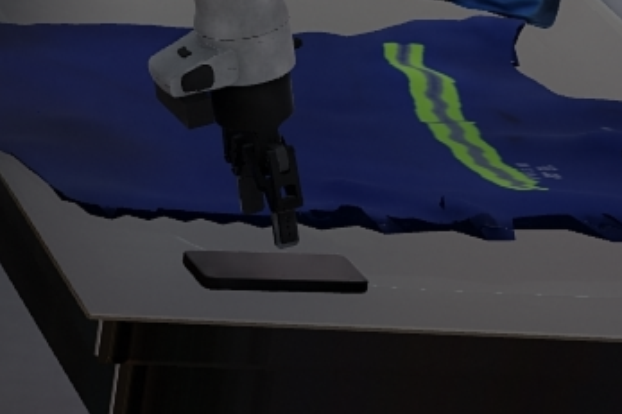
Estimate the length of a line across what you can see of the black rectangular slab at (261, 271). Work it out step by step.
Physical size ~ 16.7 cm
Endpoints: (188, 269), (363, 274)
Size in pixels = sqrt((363 - 188)**2 + (274 - 269)**2) = 175 px
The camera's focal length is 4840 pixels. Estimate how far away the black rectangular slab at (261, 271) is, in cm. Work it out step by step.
Depth = focal length * physical size / size in pixels = 4840 * 16.7 / 175 = 461.9 cm
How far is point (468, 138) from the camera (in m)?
4.981
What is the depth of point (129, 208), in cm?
460.6
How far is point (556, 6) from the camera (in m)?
5.498
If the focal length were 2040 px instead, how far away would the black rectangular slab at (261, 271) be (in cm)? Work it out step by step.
Depth = focal length * physical size / size in pixels = 2040 * 16.7 / 175 = 194.7 cm
